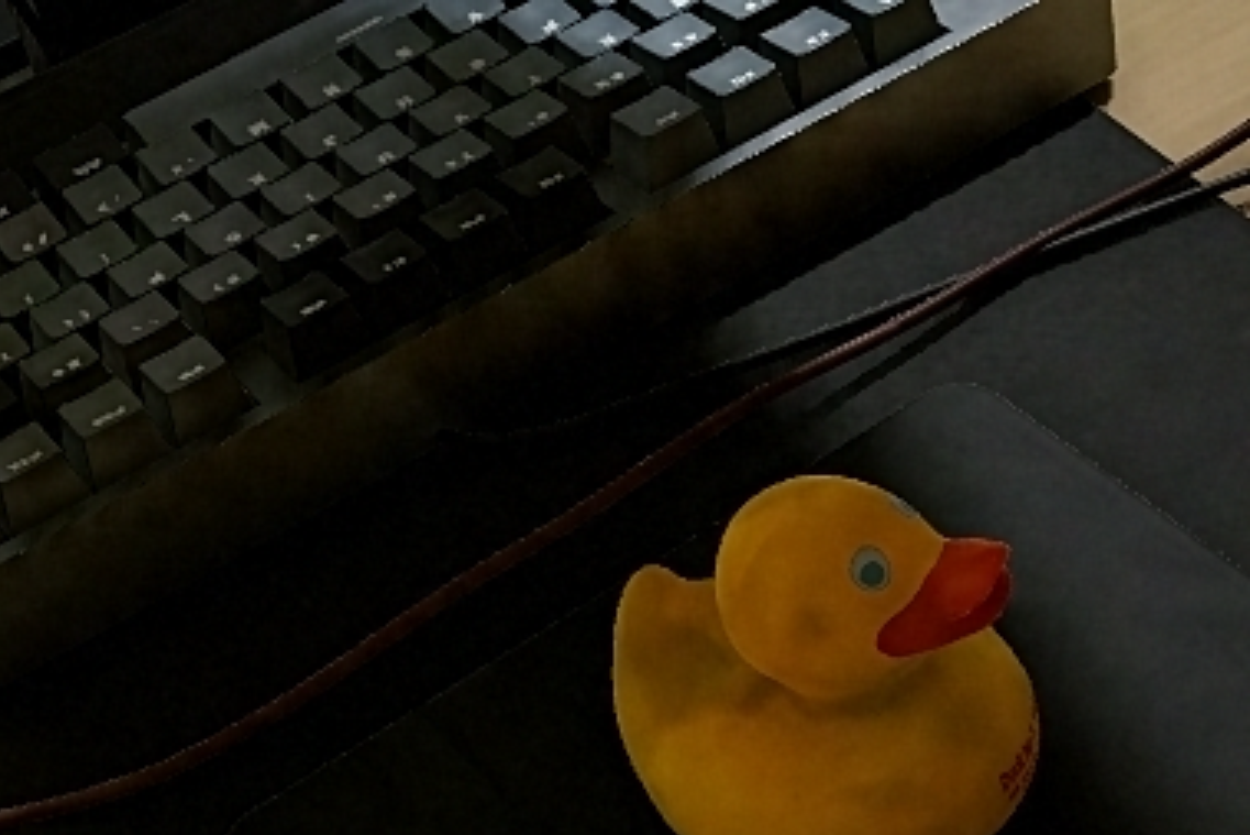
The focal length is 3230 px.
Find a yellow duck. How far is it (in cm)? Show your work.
Location: (796, 777)
Edge pixels: (619, 722), (1011, 650)
Span in the image = sqrt((1011 - 619)**2 + (722 - 650)**2) = 399 px
True span ~ 6.7 cm
Distance from the camera = focal length * true span / span in the image = 3230 * 6.7 / 399 = 54.2 cm
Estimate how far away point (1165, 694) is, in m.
0.560
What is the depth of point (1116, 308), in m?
0.657
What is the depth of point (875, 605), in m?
0.513
